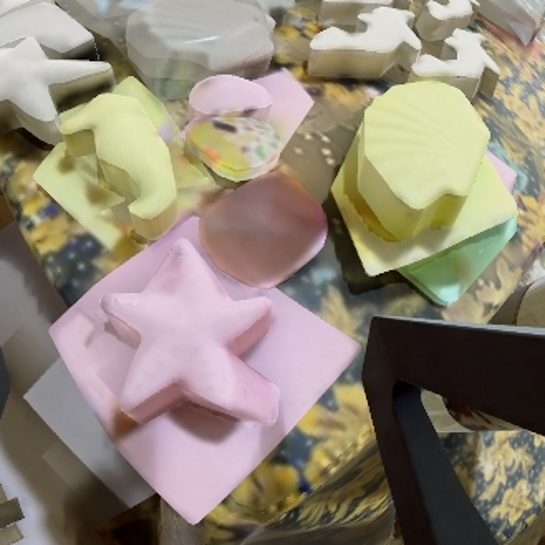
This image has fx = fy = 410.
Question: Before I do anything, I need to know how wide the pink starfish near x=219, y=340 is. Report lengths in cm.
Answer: Around 8.5 centimeters.

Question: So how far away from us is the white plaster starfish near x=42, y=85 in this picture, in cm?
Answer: Around 15.3 centimeters.

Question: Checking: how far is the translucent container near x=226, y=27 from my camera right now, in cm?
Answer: Around 15.4 centimeters.

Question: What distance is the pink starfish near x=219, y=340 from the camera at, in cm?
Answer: Around 12.2 centimeters.

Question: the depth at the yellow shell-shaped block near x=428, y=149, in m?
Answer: Around 0.122 meters.

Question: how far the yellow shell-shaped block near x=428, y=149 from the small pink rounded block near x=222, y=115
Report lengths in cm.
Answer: Around 7.9 centimeters.

